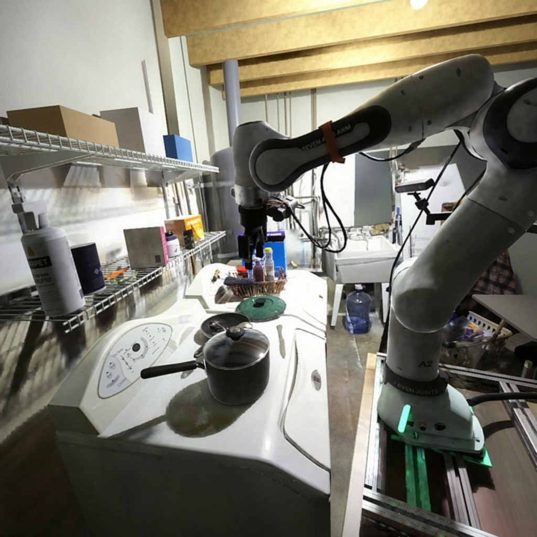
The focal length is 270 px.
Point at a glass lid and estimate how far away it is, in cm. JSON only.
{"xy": [234, 350], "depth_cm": 72.1}
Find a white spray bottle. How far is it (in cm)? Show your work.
Position in the image: (45, 256)
Edge pixels: (33, 201), (65, 314)
Apparent size = √((65 - 33)² + (314 - 201)²) = 117 px
Actual size ≈ 25.3 cm
Depth = focal length × actual size / apparent size = 270 × 25.3 / 117 = 58.4 cm
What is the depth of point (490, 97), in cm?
44.6
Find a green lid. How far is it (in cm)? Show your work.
Position in the image: (251, 307)
Edge pixels: (236, 310), (286, 305)
Apparent size = √((286 - 236)² + (310 - 305)²) = 50 px
Actual size ≈ 24.0 cm
Depth = focal length × actual size / apparent size = 270 × 24.0 / 50 = 129.6 cm
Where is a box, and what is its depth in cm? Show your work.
Position in the image: (138, 245)
Edge pixels: (143, 227), (148, 267)
Apparent size = √((148 - 143)² + (267 - 227)²) = 40 px
Actual size ≈ 14.5 cm
Depth = focal length × actual size / apparent size = 270 × 14.5 / 40 = 97.9 cm
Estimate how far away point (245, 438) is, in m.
0.62
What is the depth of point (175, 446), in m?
0.62
